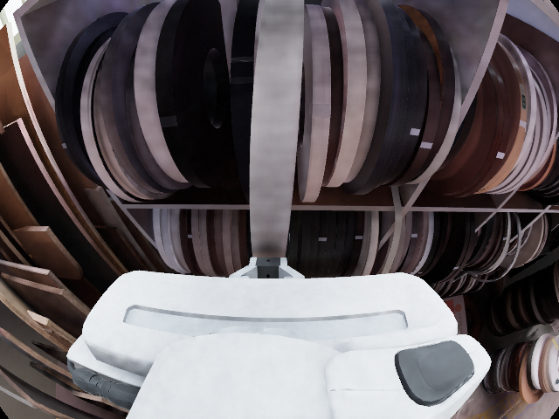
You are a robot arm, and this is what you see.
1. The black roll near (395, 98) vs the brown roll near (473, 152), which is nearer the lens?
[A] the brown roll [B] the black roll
B
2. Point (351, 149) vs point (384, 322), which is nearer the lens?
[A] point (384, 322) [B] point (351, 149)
A
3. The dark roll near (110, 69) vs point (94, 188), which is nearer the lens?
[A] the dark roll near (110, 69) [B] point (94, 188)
A
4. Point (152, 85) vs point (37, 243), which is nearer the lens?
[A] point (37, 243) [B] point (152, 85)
B
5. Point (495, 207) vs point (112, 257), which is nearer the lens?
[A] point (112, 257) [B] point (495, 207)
B
